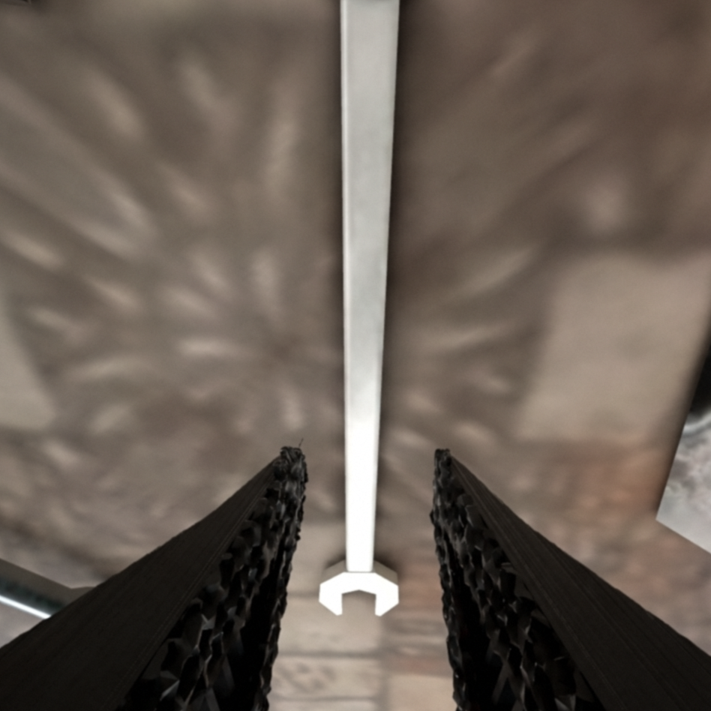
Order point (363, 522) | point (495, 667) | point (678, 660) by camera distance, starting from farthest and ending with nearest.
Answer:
point (363, 522) → point (495, 667) → point (678, 660)

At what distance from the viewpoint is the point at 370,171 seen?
0.07 m

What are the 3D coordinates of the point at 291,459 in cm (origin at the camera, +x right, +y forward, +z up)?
(-1.5, 8.6, -2.4)

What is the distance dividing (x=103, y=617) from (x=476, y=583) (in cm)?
5.3

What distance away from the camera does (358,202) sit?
0.08 metres

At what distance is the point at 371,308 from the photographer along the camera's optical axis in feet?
0.29

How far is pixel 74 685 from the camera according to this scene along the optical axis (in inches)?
1.30

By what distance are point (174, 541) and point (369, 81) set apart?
8.3cm

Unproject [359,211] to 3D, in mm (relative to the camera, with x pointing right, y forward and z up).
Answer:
(1, 78, 31)

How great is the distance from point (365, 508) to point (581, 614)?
8.7 centimetres

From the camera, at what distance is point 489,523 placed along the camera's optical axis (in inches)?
2.38

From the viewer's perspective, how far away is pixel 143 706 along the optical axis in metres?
0.03

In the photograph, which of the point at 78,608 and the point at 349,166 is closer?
the point at 78,608

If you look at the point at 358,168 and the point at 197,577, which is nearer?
the point at 197,577

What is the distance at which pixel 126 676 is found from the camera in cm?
3.4

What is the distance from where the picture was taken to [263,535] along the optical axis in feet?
0.21

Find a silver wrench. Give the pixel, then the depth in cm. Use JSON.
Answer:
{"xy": [369, 223], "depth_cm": 7.9}
